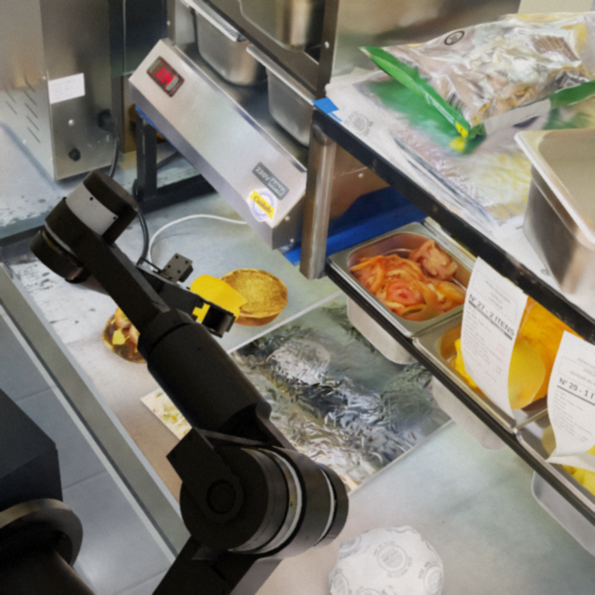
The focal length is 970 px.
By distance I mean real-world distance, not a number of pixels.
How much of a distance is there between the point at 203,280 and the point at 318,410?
25.7cm

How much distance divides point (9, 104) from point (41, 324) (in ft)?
2.630

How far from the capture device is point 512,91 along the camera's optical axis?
1.106 m

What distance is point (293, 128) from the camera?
4.463 feet

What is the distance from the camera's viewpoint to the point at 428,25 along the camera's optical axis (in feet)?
4.052

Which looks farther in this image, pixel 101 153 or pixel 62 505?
pixel 101 153

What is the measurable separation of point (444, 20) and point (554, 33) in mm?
153

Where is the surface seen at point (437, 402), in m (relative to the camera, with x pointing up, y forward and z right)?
(-0.140, 1.290, 0.186)

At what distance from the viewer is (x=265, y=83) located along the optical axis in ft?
4.864

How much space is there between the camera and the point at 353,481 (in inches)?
52.23

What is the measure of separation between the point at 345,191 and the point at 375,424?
13.41 inches

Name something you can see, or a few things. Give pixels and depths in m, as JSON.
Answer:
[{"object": "rack", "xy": [479, 331], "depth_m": 1.052}, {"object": "steel tomato pan", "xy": [407, 242], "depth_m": 1.423}]

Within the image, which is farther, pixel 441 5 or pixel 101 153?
pixel 101 153

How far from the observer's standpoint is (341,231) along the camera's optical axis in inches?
55.30

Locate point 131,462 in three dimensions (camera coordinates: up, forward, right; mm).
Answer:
(-371, 2184, -375)

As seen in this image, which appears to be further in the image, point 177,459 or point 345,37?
point 345,37

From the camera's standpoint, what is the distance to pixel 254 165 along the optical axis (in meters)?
1.359

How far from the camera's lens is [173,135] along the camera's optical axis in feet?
4.881
